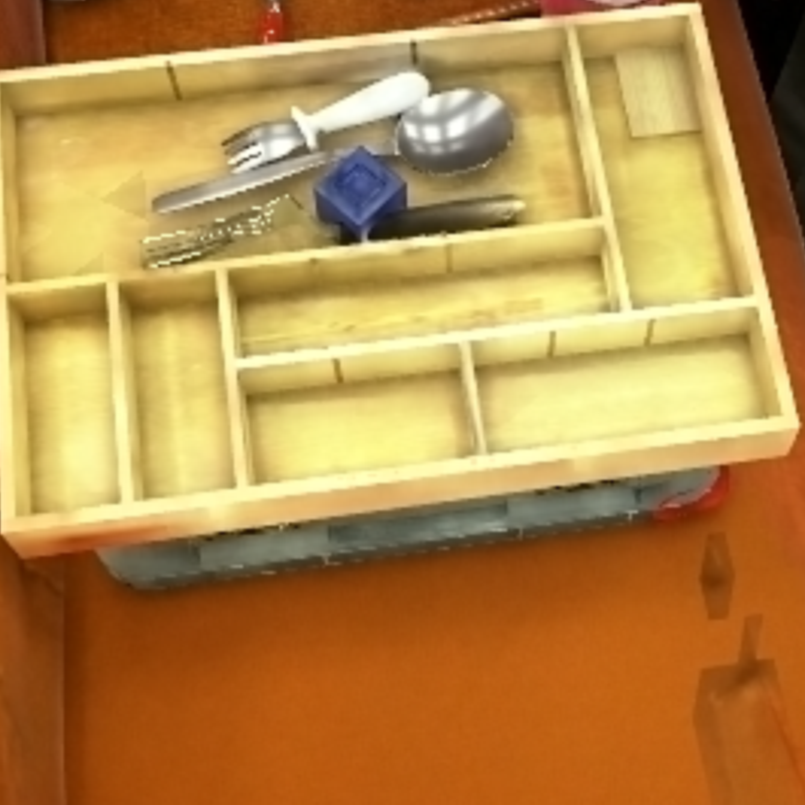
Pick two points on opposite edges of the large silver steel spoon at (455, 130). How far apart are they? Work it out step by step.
True size ≈ 7.5 cm
Endpoints: (401, 158), (506, 105)
Size in pixels = √((506 - 401)² + (158 - 105)²) = 118 px
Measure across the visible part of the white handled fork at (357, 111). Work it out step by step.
True size ≈ 13.5 cm
Endpoints: (225, 153), (431, 89)
Size in pixels = √((431 - 225)² + (153 - 89)²) = 216 px
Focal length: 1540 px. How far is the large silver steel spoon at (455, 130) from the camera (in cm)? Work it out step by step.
Depth = focal length × true size / size in pixels = 1540 × 7.5 / 118 = 97.9 cm
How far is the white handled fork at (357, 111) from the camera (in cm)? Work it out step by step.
Depth = focal length × true size / size in pixels = 1540 × 13.5 / 216 = 96.2 cm
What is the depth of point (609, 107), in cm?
99.2
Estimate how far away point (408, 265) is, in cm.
92.6
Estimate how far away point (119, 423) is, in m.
0.855
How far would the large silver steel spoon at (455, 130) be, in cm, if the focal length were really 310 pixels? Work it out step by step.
Depth = focal length × true size / size in pixels = 310 × 7.5 / 118 = 19.7 cm
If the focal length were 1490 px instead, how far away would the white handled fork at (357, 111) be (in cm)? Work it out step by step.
Depth = focal length × true size / size in pixels = 1490 × 13.5 / 216 = 93.1 cm
